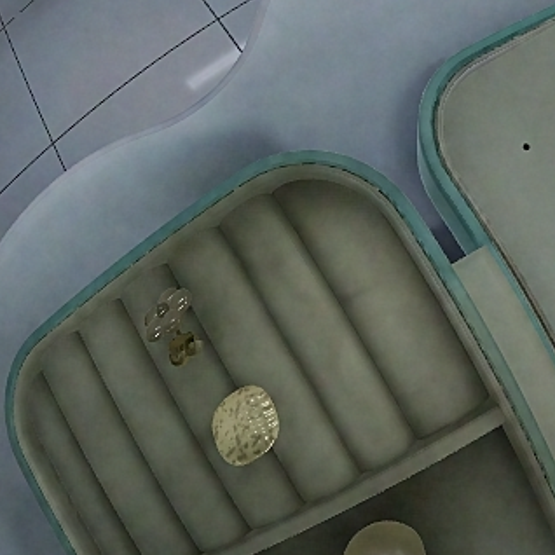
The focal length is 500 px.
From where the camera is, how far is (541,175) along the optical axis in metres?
0.090

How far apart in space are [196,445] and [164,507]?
0.017m

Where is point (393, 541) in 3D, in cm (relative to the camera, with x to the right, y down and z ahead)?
(2.4, 5.3, 9.1)

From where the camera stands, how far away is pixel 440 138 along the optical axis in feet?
0.311

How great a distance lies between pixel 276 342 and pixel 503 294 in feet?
0.146

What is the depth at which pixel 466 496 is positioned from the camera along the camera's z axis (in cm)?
10.1

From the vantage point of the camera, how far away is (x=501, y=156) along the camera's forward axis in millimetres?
93

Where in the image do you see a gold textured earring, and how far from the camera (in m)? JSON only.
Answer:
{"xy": [255, 417], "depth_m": 0.092}

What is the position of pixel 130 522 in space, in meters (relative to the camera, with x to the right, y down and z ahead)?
(-0.034, 0.055, 0.102)

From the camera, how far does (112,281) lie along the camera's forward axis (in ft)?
0.341

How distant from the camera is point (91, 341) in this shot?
0.108 metres

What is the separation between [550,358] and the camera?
8.5 cm

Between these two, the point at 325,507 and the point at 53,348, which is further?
the point at 53,348

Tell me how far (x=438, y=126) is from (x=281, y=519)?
86 mm

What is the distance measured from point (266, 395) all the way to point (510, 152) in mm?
69

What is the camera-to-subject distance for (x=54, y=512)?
104 mm
